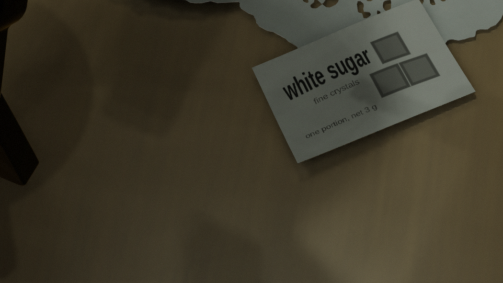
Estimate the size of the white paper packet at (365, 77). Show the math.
Physical span ~ 5.5 cm
Edges: (274, 114), (446, 45)
Span in the image = sqrt((446 - 274)**2 + (114 - 45)**2) = 185 px
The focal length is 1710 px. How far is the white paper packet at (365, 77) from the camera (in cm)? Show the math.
Depth = focal length * physical span / span in the image = 1710 * 5.5 / 185 = 50.8 cm
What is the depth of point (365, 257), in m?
0.479
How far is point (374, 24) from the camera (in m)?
0.513
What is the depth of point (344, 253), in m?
0.480
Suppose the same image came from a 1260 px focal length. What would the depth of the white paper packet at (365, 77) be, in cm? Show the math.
Depth = focal length * physical span / span in the image = 1260 * 5.5 / 185 = 37.5 cm
